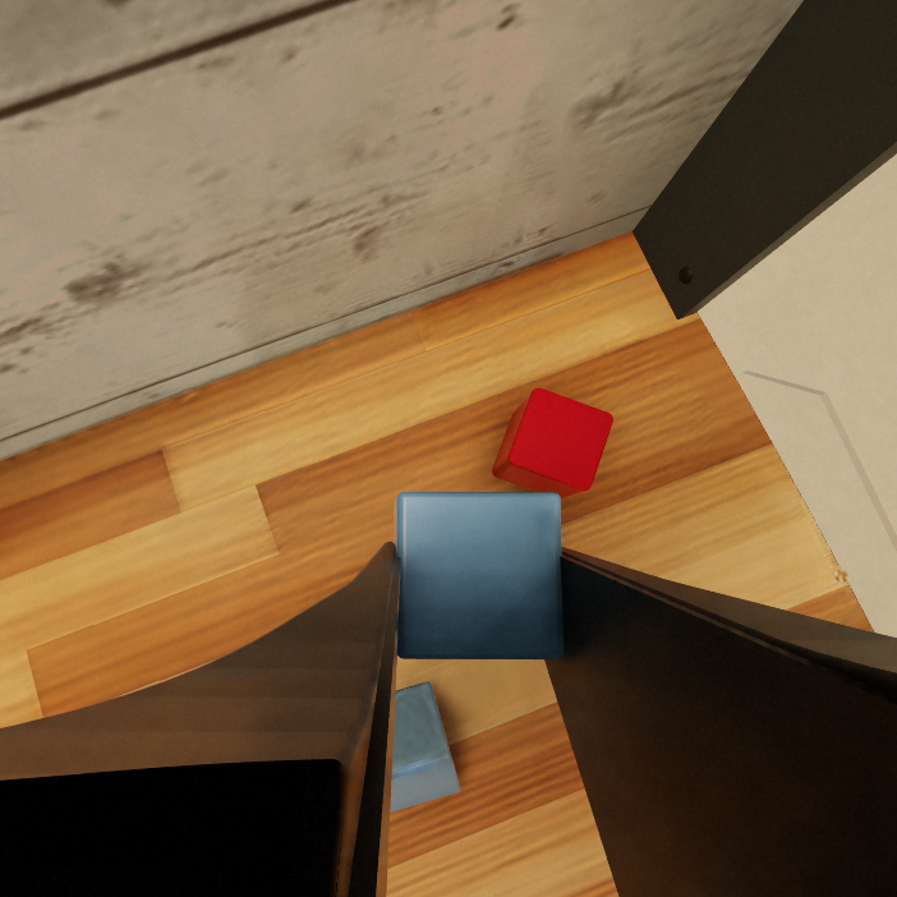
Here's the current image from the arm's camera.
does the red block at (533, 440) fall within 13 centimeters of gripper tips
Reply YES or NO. YES
